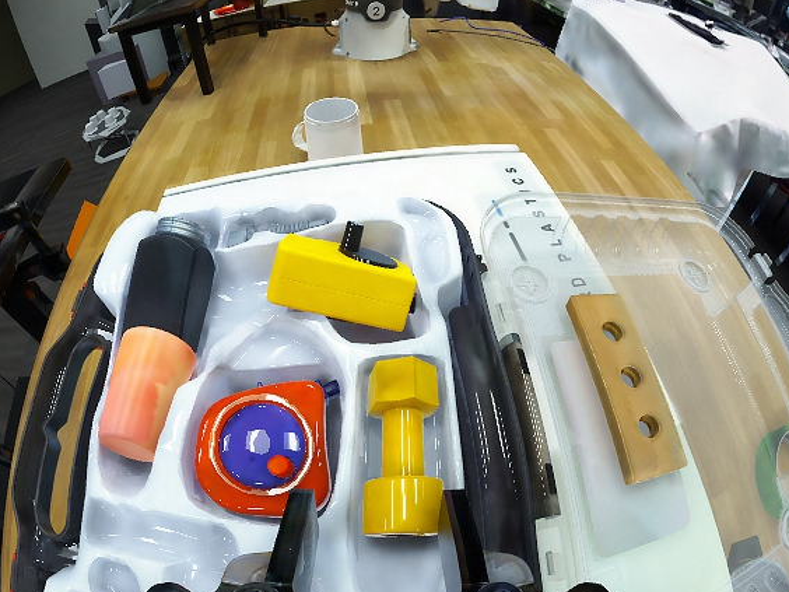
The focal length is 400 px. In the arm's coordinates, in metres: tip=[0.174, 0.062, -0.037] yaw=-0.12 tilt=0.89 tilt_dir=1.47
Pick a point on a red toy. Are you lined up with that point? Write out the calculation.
Red toy: at (242, 444)
Where the gripper would land if lowered straight down: (378, 509)
Offset right in the image ~ -0.051 m
Offset up in the image ~ 0.022 m
Image right, in the arm's axes = (cos(yaw), sin(yaw)) = (cos(-0.12), sin(-0.12)) = (0.993, -0.120)
Image up, in the arm's axes = (-sin(yaw), cos(yaw)) = (0.120, 0.993)
Move = offset right * image right + offset up * image up = -0.051 * (0.993, -0.120) + 0.022 * (0.120, 0.993) = (-0.048, 0.028) m
New position = tip + move = (0.174, 0.062) + (-0.048, 0.028) = (0.126, 0.090) m
Distance to move = sqrt((-0.048)**2 + 0.028**2) = 0.056 m
Lined up (within 0.02 m)? 0.056 >= 0.02, so no
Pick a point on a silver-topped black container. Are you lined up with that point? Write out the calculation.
Silver-topped black container: at (168, 294)
Where the gripper would land if lowered straight down: (378, 509)
Offset right in the image ~ -0.102 m
Offset up in the image ~ 0.089 m
Image right, in the arm's axes = (cos(yaw), sin(yaw)) = (cos(-0.12), sin(-0.12)) = (0.993, -0.120)
Image up, in the arm's axes = (-sin(yaw), cos(yaw)) = (0.120, 0.993)
Move = offset right * image right + offset up * image up = -0.102 * (0.993, -0.120) + 0.089 * (0.120, 0.993) = (-0.091, 0.101) m
New position = tip + move = (0.174, 0.062) + (-0.091, 0.101) = (0.083, 0.163) m
Distance to move = sqrt((-0.091)**2 + 0.101**2) = 0.136 m
Lined up (within 0.02 m)? 0.136 >= 0.02, so no
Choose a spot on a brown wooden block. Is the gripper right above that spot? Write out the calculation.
Brown wooden block: at (617, 403)
Where the gripper would land if lowered straight down: (378, 509)
Offset right in the image ~ 0.123 m
Offset up in the image ~ 0.046 m
Image right, in the arm's axes = (cos(yaw), sin(yaw)) = (cos(-0.12), sin(-0.12)) = (0.993, -0.120)
Image up, in the arm's axes = (-sin(yaw), cos(yaw)) = (0.120, 0.993)
Move = offset right * image right + offset up * image up = 0.123 * (0.993, -0.120) + 0.046 * (0.120, 0.993) = (0.128, 0.031) m
New position = tip + move = (0.174, 0.062) + (0.128, 0.031) = (0.302, 0.093) m
Distance to move = sqrt(0.128**2 + 0.031**2) = 0.132 m
Lined up (within 0.02 m)? 0.132 >= 0.02, so no
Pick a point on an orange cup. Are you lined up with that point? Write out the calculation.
Orange cup: at (143, 423)
Where the gripper would land if lowered straight down: (378, 509)
Offset right in the image ~ -0.097 m
Offset up in the image ~ 0.026 m
Image right, in the arm's axes = (cos(yaw), sin(yaw)) = (cos(-0.12), sin(-0.12)) = (0.993, -0.120)
Image up, in the arm's axes = (-sin(yaw), cos(yaw)) = (0.120, 0.993)
Move = offset right * image right + offset up * image up = -0.097 * (0.993, -0.120) + 0.026 * (0.120, 0.993) = (-0.093, 0.037) m
New position = tip + move = (0.174, 0.062) + (-0.093, 0.037) = (0.081, 0.099) m
Distance to move = sqrt((-0.093)**2 + 0.037**2) = 0.100 m
Lined up (within 0.02 m)? 0.100 >= 0.02, so no
